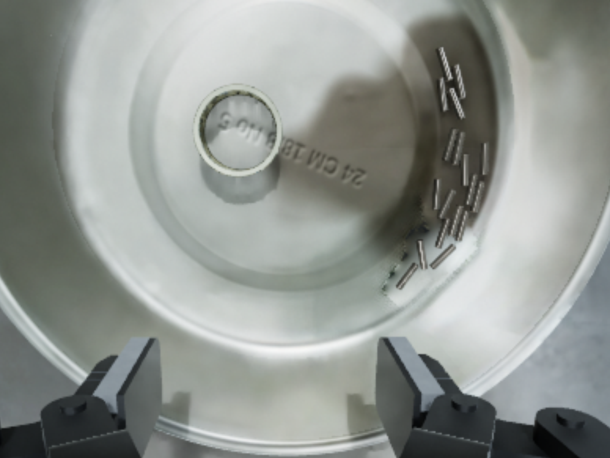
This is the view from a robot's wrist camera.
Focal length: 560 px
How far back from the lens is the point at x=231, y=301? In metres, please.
The point at x=231, y=301 lies at roughly 0.242 meters from the camera.
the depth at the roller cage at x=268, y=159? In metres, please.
In camera coordinates, the roller cage at x=268, y=159 has a depth of 0.212 meters.
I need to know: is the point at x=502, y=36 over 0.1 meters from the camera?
yes
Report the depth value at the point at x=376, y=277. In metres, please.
From the look of it, the point at x=376, y=277 is 0.244 meters from the camera.
